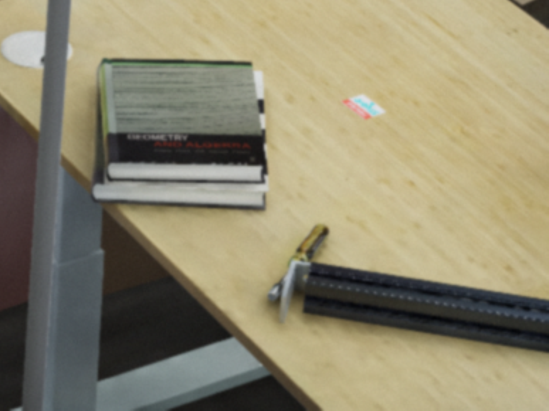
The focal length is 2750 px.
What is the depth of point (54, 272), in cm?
398.2
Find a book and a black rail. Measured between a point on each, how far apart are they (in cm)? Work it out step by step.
Book: pixel (209, 194), depth ≈ 339.5 cm
Black rail: pixel (414, 301), depth ≈ 318.7 cm
Offset in the image plane ≈ 26.5 cm
Depth offset = 339.5 − 318.7 = 20.8 cm
Distance = √(offset in the image plane² + depth offset²) = √(26.5² + 20.8²) = 33.7 cm
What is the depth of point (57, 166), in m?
2.90
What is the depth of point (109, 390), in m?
4.22
